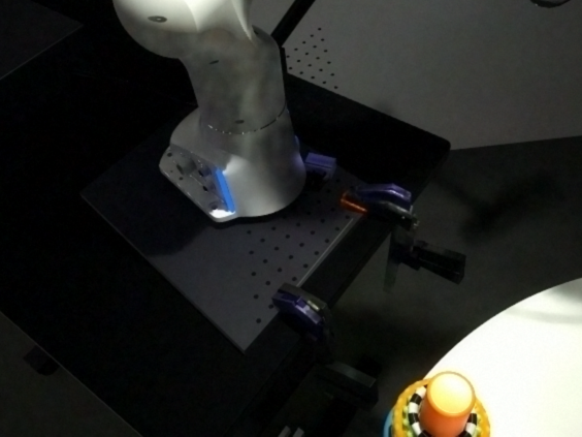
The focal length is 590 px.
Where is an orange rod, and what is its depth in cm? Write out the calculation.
Location: (447, 397)
Edge pixels: (424, 398), (471, 411)
Size in pixels = sqrt((471 - 424)^2 + (411 - 398)^2) = 49 px
Real size ≈ 3.9 cm
Depth = focal length * real size / size in pixels = 590 * 3.9 / 49 = 47.0 cm
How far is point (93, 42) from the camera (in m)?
1.16
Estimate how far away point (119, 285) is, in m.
0.79
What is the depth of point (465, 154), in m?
2.28
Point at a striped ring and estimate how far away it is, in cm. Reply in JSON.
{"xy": [415, 423], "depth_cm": 51.3}
